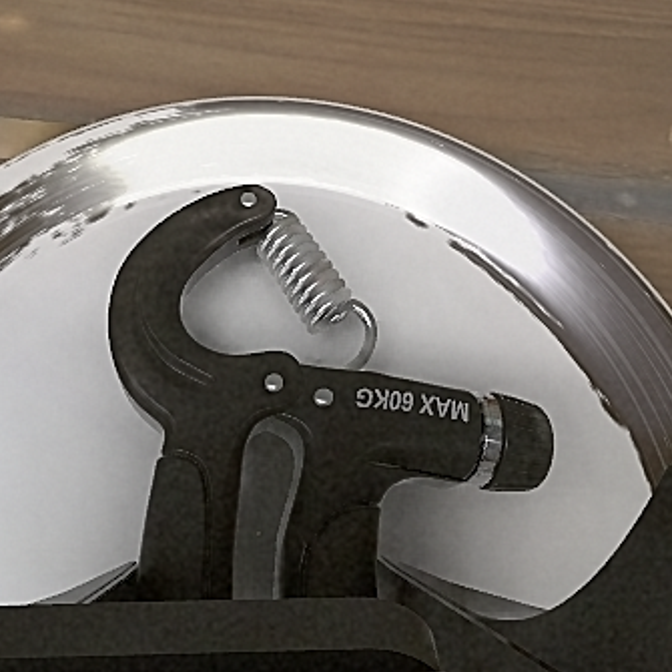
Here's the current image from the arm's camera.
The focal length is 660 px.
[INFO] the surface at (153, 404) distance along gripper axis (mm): 17
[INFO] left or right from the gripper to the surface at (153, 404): left
